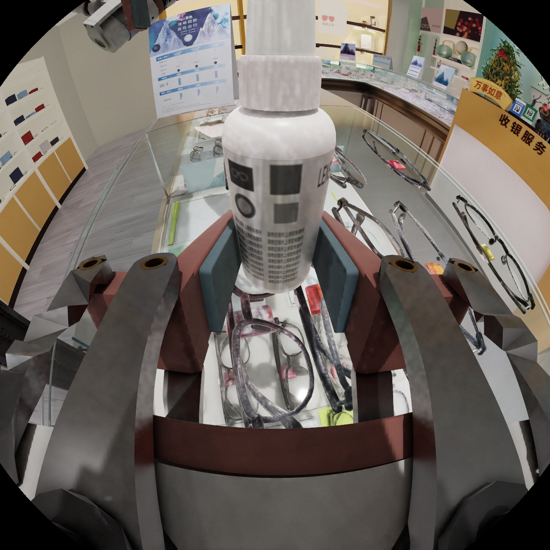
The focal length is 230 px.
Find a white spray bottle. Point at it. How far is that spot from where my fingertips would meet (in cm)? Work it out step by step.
Where the fingertips would meet: at (277, 231), depth ≈ 10.6 cm
White spray bottle: at (285, 181), depth ≈ 5.4 cm
Ahead = object depth - fingertip depth = 5.4 - 10.6 = -5.2 cm
Right of the fingertips ≈ 0.2 cm
Down from the fingertips ≈ -0.3 cm
Distance = √(ahead² + right² + down²) = √((-5.2)² + 0.2² + (-0.3)²) = 5.2 cm
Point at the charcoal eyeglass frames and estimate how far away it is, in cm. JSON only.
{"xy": [395, 167], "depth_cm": 25.2}
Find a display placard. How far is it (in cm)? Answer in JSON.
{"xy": [185, 75], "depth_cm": 37.0}
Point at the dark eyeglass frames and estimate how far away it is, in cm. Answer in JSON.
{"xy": [396, 224], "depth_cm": 18.0}
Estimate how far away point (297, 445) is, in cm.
1.7
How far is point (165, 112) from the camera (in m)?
0.433
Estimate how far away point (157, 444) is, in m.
0.016
